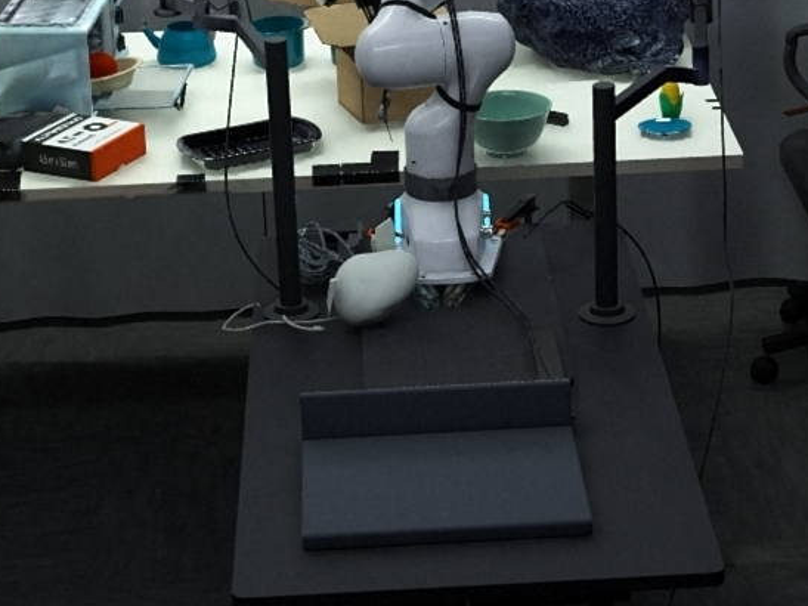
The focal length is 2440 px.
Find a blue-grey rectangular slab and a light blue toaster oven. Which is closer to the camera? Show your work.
Blue-grey rectangular slab: pixel (476, 494), depth ≈ 318.0 cm
Light blue toaster oven: pixel (43, 80), depth ≈ 447.4 cm
Comparison: 318.0 < 447.4
Answer: blue-grey rectangular slab
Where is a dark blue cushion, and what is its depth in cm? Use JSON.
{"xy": [618, 27], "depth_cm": 475.8}
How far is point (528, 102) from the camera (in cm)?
438.0
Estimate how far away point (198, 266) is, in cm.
555.5
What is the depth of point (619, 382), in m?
3.546
